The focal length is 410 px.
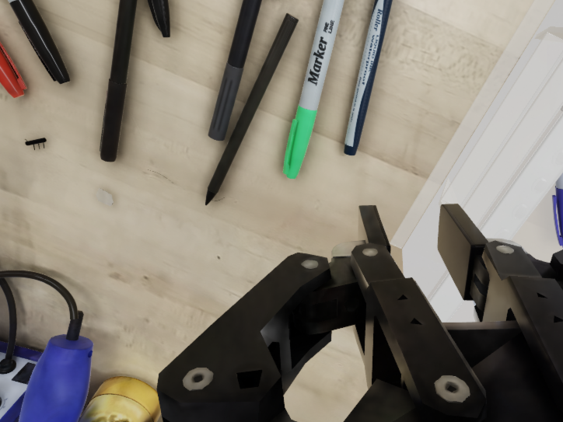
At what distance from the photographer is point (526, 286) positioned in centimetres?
9.4

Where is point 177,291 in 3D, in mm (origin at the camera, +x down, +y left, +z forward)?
(68, 86, 363)

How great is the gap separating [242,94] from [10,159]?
0.616ft

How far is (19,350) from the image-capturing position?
411 mm

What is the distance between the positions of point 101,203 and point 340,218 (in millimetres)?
185

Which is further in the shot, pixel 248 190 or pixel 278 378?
pixel 248 190

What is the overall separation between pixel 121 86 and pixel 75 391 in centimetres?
22.2

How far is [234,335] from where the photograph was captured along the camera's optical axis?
9.4 cm

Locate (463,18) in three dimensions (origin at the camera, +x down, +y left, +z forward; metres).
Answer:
(-0.114, -0.107, 0.233)

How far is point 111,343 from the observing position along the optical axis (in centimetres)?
40.4

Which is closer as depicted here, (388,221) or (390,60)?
(390,60)

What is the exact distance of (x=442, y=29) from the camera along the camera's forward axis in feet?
0.781

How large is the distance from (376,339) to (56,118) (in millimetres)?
294

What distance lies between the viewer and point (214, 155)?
30.2 cm

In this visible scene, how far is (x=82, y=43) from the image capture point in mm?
284

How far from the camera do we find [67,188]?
0.336 m

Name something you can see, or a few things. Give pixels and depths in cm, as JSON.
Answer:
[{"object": "marker", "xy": [323, 41], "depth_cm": 24.3}, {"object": "dark blue pen", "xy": [373, 45], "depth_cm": 24.0}, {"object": "long black pen", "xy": [244, 33], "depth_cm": 25.1}]

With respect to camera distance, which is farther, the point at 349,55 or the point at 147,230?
the point at 147,230
